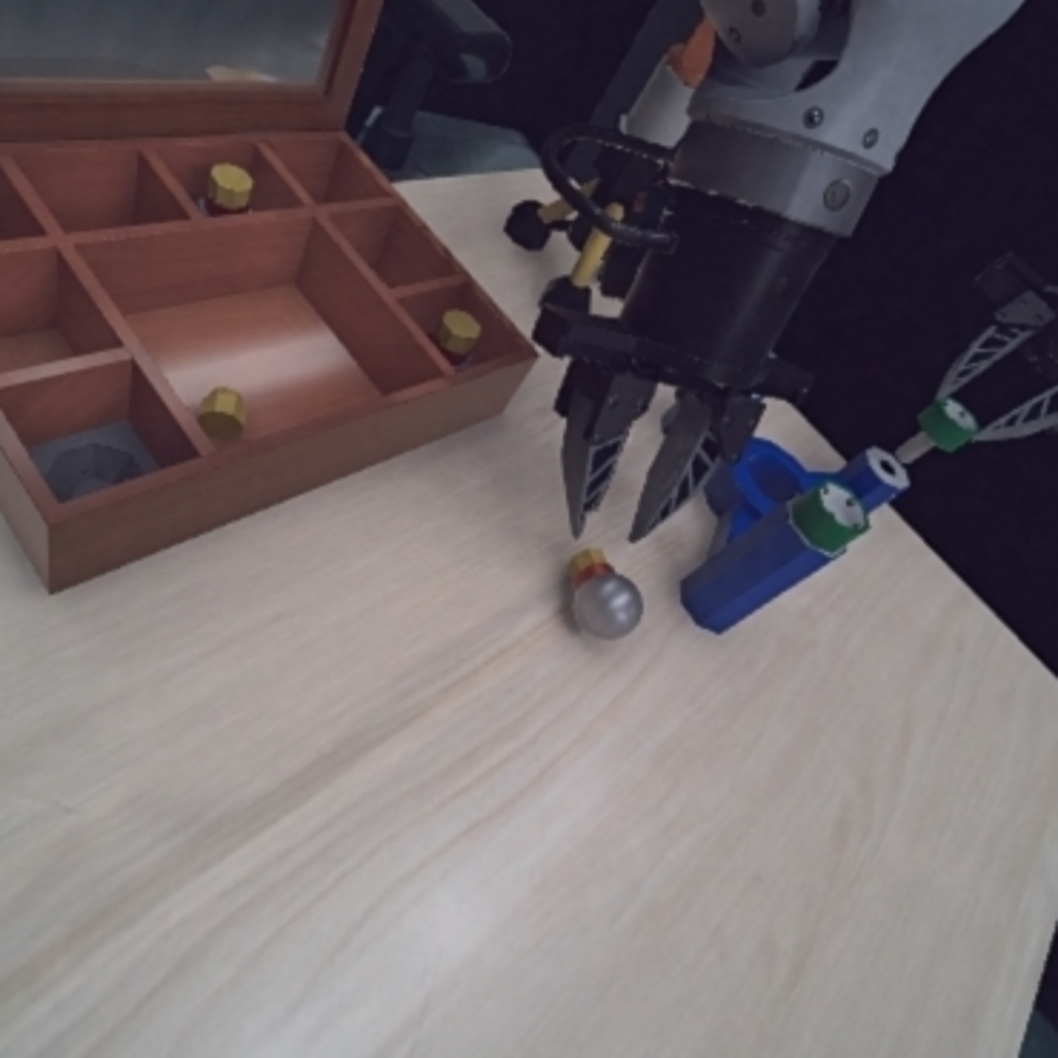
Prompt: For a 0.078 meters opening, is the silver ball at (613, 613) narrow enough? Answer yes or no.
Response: Yes

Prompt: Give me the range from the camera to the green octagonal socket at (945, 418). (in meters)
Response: 0.467 meters

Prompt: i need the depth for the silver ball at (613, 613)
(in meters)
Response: 0.355 meters

